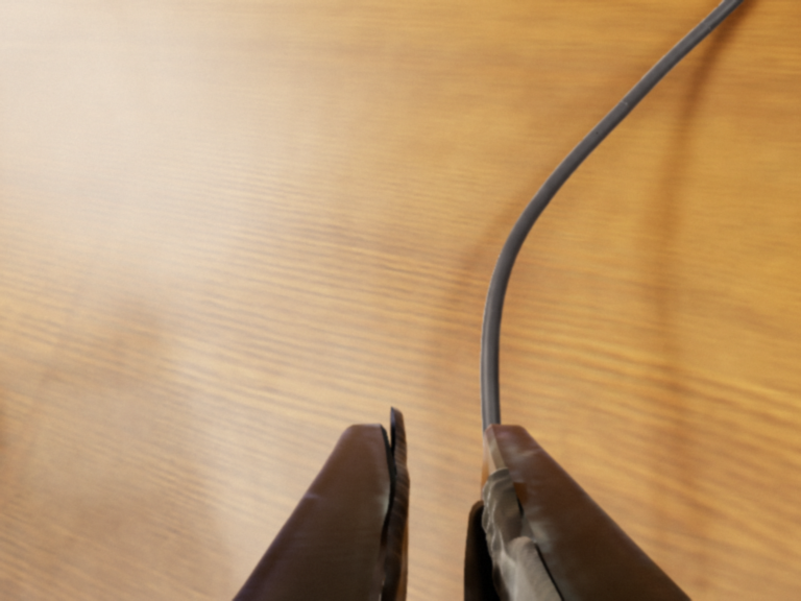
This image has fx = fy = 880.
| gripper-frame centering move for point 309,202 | 3.1 centimetres to the left and 5.1 centimetres down |
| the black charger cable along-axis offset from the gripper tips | 8.2 centimetres |
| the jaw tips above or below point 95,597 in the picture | above |
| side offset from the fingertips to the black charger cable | 1.5 centimetres to the right |
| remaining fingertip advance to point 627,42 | 17.8 centimetres |
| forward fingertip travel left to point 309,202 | 17.7 centimetres |
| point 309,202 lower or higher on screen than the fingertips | higher |
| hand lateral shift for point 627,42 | 5.8 centimetres to the right |
